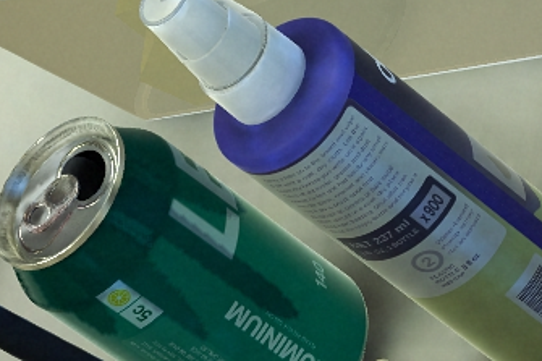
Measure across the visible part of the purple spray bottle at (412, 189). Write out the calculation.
True size ~ 5.0 cm
Opposite edges: (358, 258), (462, 129)
Size in the image = sqrt((462 - 358)**2 + (258 - 129)**2) = 166 px
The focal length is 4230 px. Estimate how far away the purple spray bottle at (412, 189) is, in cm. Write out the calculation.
Distance = focal length * true size / size in the image = 4230 * 5.0 / 166 = 127.4 cm
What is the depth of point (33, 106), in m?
1.57
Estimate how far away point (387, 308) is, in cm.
137.5
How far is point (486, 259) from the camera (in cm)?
126.7
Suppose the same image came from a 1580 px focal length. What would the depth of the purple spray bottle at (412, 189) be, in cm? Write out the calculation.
Distance = focal length * true size / size in the image = 1580 * 5.0 / 166 = 47.6 cm
